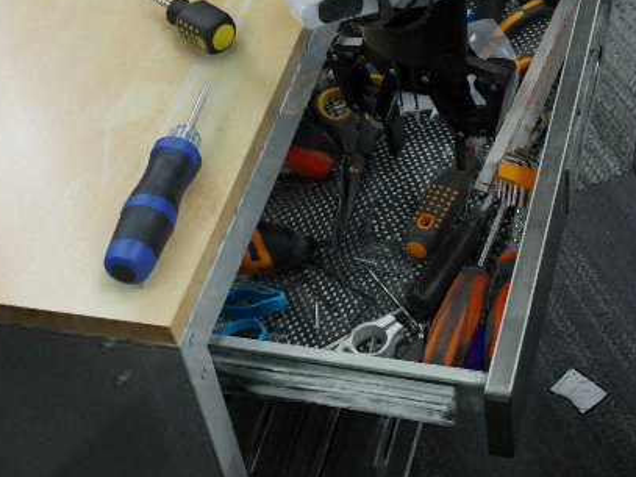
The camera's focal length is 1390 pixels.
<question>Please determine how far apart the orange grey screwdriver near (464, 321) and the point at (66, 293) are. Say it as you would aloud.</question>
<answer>Twenty-eight centimetres</answer>
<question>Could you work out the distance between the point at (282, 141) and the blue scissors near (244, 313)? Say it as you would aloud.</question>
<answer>Thirteen centimetres</answer>
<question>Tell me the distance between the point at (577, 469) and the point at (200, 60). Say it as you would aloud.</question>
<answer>Ninety-four centimetres</answer>
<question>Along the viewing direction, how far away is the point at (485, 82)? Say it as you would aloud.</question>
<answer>Ninety-seven centimetres</answer>
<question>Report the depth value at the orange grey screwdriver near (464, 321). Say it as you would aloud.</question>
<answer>Ninety-nine centimetres</answer>
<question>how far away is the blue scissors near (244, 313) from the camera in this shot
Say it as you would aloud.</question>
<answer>One hundred four centimetres</answer>
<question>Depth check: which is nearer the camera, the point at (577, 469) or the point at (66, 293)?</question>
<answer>The point at (66, 293)</answer>
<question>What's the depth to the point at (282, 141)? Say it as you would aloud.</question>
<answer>One hundred six centimetres</answer>
